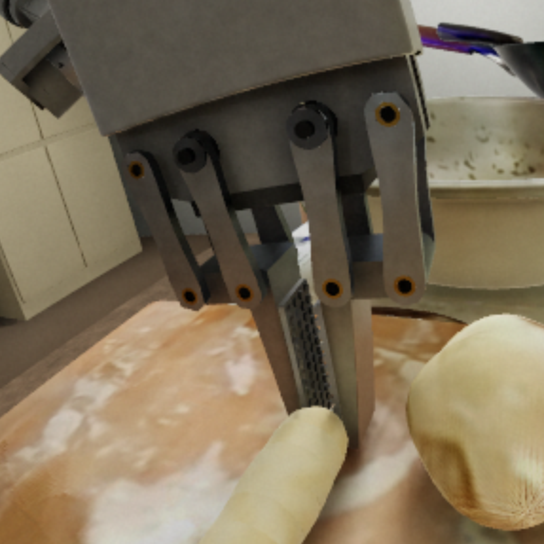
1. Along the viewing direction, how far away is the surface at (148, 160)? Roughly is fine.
14 cm
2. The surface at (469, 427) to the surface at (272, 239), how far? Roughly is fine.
9 cm
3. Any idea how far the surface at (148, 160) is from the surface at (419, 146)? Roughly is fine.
8 cm
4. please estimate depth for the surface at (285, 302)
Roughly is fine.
15 cm
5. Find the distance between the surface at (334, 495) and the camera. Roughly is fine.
15 cm
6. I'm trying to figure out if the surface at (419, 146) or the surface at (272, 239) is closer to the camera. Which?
the surface at (419, 146)
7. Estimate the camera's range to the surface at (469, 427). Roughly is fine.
12 cm
